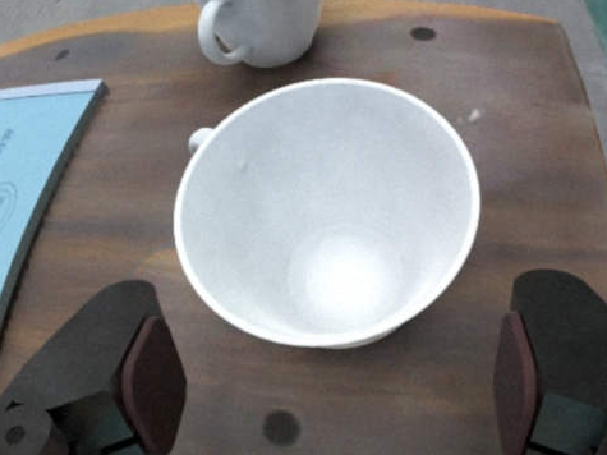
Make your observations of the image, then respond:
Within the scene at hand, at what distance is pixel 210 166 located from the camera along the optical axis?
14.3cm

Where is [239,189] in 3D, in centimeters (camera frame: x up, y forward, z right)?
(1.4, 15.8, -2.3)

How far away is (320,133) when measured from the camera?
160mm

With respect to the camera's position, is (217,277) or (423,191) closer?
(217,277)

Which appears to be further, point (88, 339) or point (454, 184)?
point (454, 184)

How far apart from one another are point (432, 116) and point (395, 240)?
0.067 meters

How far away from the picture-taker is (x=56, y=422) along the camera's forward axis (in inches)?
3.04

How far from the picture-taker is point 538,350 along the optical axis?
76mm

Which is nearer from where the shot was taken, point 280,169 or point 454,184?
point 454,184

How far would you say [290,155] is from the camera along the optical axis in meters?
0.166

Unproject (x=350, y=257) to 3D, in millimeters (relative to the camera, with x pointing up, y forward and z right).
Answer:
(-13, 192, 21)

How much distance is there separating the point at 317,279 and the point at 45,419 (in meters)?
0.133

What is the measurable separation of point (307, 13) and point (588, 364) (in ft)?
0.731

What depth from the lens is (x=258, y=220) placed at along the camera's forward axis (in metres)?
0.173

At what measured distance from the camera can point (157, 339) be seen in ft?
0.348

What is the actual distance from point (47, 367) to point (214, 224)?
7.3 centimetres

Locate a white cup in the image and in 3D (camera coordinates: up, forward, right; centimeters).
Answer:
(279,228), at (0.0, 18.5, -1.0)

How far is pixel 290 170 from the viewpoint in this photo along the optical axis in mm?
171
